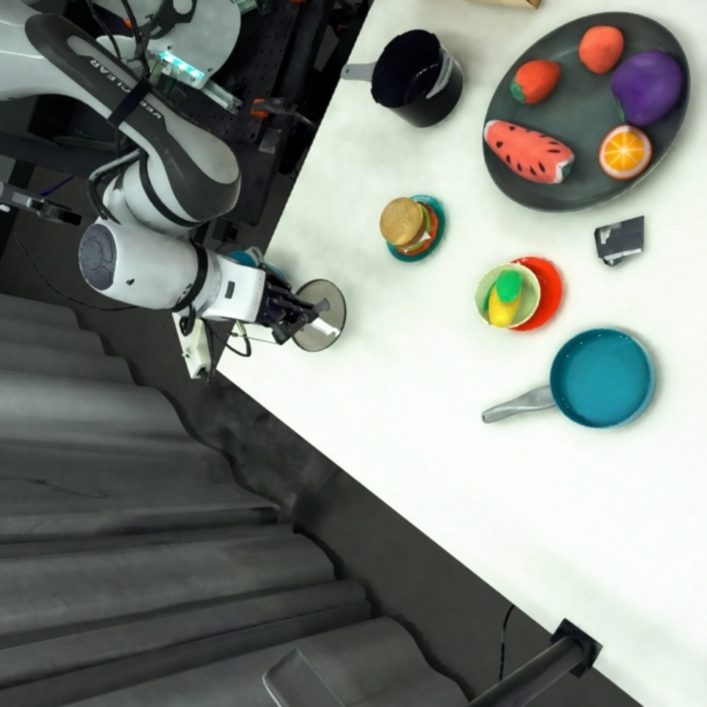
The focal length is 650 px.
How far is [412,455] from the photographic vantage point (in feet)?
2.943

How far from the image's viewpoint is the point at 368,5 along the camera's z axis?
42.51 inches

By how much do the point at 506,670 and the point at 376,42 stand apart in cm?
137.8

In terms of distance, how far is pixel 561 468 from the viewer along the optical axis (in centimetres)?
76.9

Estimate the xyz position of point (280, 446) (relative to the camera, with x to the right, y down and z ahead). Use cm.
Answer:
(-23.6, 29.9, 211.0)

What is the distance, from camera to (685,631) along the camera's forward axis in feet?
2.182

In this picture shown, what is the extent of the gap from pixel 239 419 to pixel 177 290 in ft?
5.073

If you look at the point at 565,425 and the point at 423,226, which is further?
the point at 423,226

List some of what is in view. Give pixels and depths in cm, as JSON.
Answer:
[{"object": "teal frying pan", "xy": [611, 363], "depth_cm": 74.9}, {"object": "purple plush eggplant", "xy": [643, 103], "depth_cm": 71.8}, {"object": "black pot", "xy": [423, 100], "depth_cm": 89.8}, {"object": "orange slice", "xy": [625, 143], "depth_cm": 73.3}, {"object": "toy hamburger", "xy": [403, 218], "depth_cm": 88.9}, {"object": "red strawberry", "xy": [526, 84], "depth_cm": 82.2}]

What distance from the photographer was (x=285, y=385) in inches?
42.00

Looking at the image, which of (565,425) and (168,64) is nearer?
(565,425)

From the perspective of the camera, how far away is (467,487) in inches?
33.05

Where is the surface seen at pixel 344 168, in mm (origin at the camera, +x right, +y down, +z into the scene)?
(-14, -302, 1063)

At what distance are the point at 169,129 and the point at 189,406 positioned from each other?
1.848 metres

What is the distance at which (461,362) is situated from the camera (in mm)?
873

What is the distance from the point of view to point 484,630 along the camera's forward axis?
158.8 centimetres

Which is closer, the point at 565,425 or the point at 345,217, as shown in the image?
the point at 565,425

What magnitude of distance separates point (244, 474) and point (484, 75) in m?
1.598
